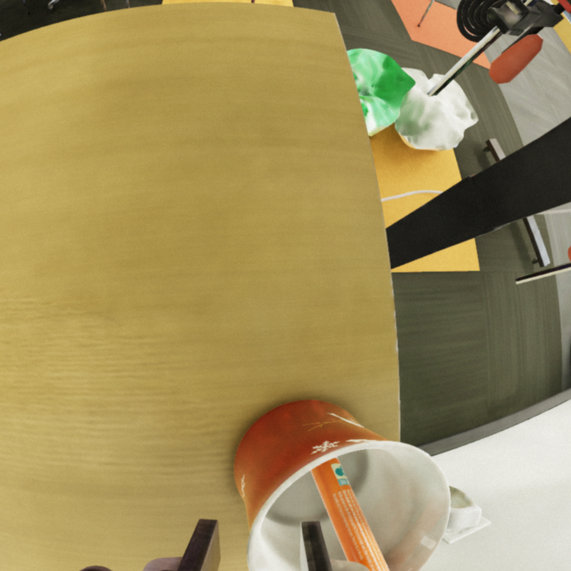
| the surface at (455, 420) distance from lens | 1026 millimeters |
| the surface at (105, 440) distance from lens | 170 millimeters |
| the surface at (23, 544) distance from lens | 137 millimeters |
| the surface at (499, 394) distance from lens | 1084 millimeters |
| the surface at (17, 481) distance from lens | 148 millimeters |
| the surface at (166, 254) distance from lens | 196 millimeters |
